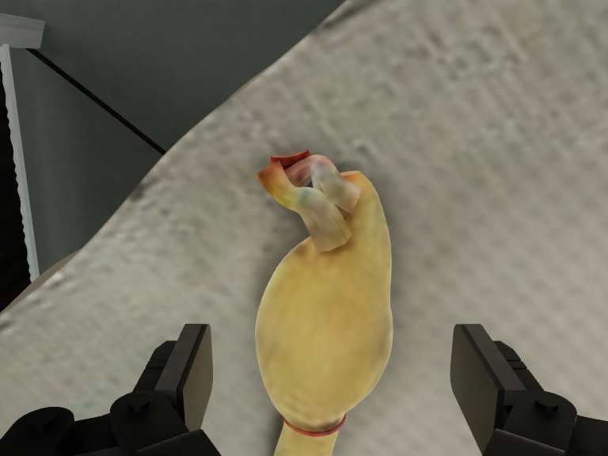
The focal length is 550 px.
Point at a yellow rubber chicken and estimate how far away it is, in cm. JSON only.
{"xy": [340, 275], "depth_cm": 16.1}
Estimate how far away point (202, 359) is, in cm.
15.0
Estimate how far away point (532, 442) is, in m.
0.100
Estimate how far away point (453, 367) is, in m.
0.164
